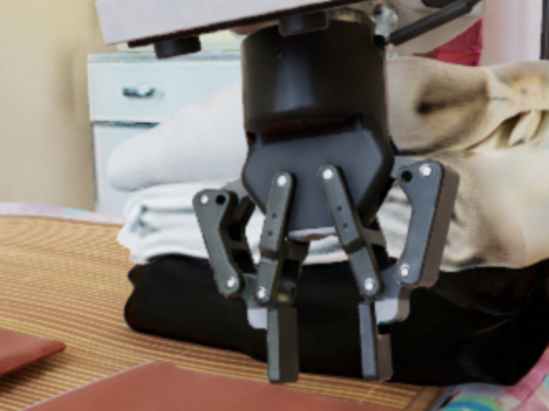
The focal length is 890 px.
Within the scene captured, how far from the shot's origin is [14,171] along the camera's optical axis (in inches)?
83.55

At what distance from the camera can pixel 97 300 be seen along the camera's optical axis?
0.81 m

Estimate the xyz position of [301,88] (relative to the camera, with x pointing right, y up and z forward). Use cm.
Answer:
(1.3, 5.5, 41.9)

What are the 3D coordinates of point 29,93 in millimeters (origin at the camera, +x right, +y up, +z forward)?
(-580, 265, 2145)

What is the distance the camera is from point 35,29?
215.0 centimetres

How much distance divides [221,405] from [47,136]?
177.5 centimetres

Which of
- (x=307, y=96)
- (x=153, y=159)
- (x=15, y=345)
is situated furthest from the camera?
(x=153, y=159)

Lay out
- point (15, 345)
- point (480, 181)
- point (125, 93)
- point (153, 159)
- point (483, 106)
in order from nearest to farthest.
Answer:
point (480, 181) < point (483, 106) < point (15, 345) < point (153, 159) < point (125, 93)

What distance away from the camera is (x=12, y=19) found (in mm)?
2090

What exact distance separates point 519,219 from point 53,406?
0.30 m

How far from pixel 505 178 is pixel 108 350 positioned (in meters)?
0.34

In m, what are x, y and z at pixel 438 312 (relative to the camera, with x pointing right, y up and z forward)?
(0.108, -0.071, 0.581)

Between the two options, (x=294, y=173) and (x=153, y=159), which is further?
(x=153, y=159)

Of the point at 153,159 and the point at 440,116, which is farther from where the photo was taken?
the point at 153,159

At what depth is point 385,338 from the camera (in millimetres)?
427

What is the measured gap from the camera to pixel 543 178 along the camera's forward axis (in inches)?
21.75

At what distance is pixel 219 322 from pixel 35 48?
162.8 centimetres

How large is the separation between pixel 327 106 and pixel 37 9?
1.88 meters

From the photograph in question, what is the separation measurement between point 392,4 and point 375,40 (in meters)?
0.02

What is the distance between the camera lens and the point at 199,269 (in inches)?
26.64

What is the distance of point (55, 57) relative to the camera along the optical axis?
2207 millimetres

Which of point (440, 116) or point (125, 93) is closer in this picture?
point (440, 116)

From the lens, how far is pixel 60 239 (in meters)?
1.01
